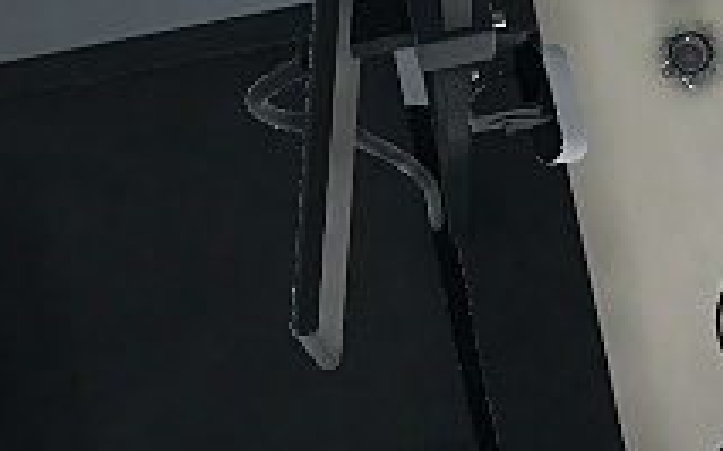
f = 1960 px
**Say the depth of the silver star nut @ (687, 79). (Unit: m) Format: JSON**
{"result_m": 1.62}

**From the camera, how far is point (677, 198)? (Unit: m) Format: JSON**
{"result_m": 1.62}

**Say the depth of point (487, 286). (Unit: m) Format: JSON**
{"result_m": 1.58}

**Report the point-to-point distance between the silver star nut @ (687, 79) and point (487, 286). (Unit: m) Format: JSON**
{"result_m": 0.25}

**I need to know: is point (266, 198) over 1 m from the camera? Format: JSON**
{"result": true}

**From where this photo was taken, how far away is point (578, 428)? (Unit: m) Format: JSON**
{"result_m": 1.56}

